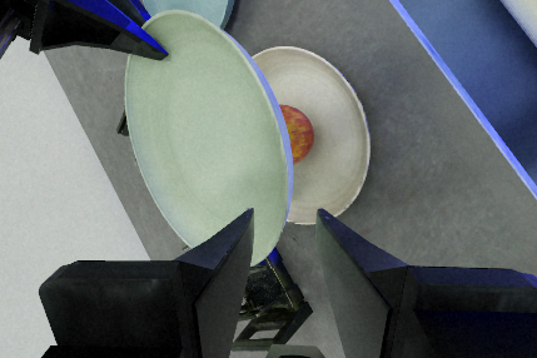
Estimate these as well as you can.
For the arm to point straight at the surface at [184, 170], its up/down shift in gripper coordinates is 32 mm down.
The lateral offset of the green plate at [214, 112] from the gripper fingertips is 53 mm left.
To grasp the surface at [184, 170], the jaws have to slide left.
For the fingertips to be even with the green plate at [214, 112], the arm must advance 103 mm.
